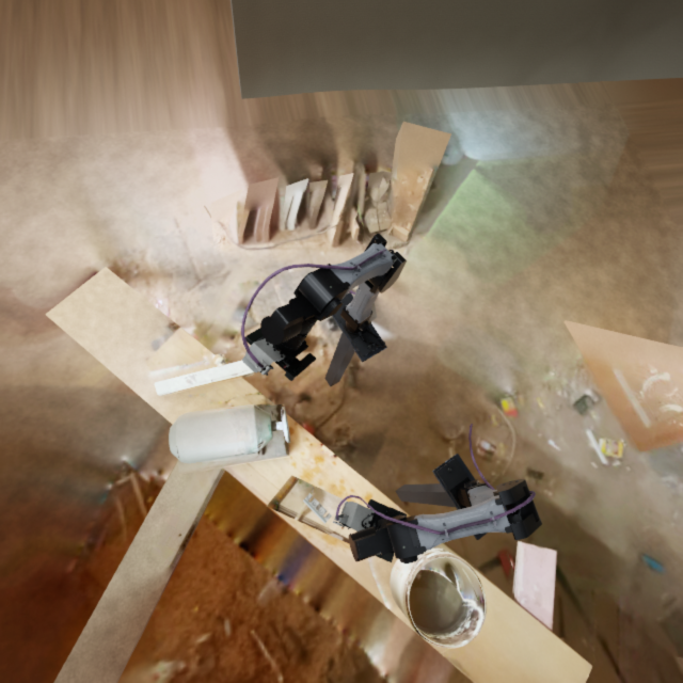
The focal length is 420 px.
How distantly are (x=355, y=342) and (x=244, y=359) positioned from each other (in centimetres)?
56.1

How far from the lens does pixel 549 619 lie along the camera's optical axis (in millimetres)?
1185

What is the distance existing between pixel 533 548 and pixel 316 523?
654 millimetres

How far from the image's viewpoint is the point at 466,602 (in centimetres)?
107.1

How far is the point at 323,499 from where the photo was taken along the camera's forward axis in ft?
3.812

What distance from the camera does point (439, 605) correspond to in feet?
3.543

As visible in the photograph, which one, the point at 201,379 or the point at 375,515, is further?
the point at 201,379

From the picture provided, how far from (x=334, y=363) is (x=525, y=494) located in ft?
3.328

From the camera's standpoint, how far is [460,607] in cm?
108.5

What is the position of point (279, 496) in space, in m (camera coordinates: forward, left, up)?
(1.149, 0.171, -0.425)

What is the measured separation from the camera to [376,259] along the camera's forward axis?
0.907m

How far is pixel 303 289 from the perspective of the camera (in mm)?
811

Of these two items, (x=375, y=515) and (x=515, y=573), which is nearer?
(x=375, y=515)

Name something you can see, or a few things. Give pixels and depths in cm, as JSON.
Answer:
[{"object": "pink wooden beam", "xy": [530, 580], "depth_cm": 121.4}, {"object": "pale wooden board", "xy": [289, 498], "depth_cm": 115.1}, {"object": "long white block", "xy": [208, 378], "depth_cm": 120.4}]

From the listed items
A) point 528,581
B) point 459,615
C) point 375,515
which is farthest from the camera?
point 528,581

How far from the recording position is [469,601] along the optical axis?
106.3 cm

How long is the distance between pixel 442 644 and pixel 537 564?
0.442 metres

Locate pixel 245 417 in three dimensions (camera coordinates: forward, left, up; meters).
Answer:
(1.003, 0.228, -0.182)
